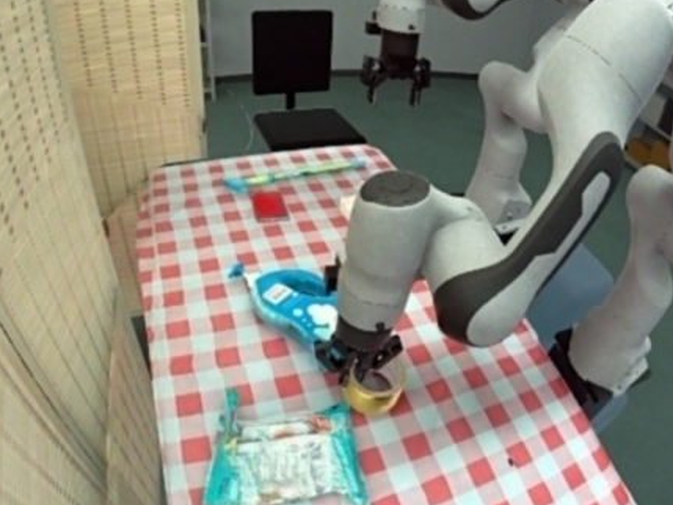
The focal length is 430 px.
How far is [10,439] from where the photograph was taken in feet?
1.03

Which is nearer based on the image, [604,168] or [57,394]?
[604,168]

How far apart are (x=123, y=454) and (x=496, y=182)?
1.06m

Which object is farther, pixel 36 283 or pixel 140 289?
pixel 140 289

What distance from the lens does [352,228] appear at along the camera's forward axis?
0.45 meters

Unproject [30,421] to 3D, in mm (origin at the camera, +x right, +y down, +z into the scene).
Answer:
(-340, 196, 379)

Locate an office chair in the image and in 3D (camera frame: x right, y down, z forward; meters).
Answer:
(283, 36), at (-0.219, -1.062, 1.951)

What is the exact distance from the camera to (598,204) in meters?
0.36

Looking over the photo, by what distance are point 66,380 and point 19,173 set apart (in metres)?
0.31

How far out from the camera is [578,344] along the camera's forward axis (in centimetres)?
76.7

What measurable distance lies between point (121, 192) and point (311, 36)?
1311 mm

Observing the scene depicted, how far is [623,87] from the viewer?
0.33m

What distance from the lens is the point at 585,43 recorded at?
13.39 inches

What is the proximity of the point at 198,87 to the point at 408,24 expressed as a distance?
2.193 ft

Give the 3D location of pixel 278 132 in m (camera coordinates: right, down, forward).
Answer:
(-0.253, -0.552, 1.934)

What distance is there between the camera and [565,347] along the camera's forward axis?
79.6 centimetres

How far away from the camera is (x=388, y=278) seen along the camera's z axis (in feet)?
1.51

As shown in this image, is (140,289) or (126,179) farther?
(140,289)
